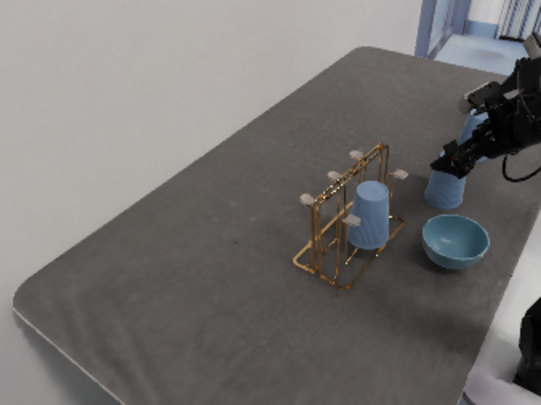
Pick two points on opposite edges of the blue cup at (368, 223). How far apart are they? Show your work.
Real span ≈ 12.7 cm
Edges: (368, 181), (368, 249)
Span in pixels = 249 - 181 = 68 px
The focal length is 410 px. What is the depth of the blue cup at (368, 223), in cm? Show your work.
Depth = focal length * real span / span in pixels = 410 * 12.7 / 68 = 76.6 cm
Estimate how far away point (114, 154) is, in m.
0.879
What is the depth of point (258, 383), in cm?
65.1
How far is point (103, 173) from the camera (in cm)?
87.4
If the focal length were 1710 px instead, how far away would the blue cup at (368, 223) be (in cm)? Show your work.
Depth = focal length * real span / span in pixels = 1710 * 12.7 / 68 = 319.4 cm
